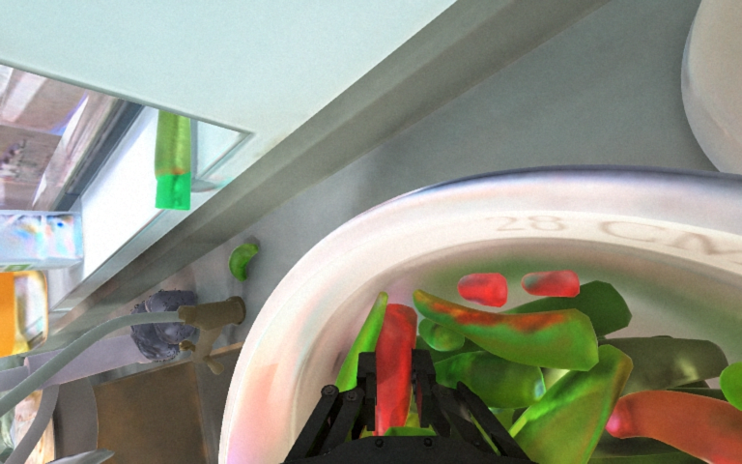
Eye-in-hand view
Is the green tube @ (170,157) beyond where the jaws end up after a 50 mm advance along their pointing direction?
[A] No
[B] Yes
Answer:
B
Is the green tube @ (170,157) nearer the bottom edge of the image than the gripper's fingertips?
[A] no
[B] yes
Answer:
A
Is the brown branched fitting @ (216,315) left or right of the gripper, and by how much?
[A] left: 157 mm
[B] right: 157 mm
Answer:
A
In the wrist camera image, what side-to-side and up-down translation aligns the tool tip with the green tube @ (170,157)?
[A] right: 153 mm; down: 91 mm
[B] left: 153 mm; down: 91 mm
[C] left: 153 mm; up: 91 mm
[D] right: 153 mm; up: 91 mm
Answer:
C
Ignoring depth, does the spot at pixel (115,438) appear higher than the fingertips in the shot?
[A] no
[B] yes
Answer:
A
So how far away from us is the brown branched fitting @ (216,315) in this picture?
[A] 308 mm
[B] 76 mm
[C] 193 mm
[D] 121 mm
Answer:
A
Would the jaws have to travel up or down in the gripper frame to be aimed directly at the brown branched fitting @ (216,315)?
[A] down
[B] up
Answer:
A
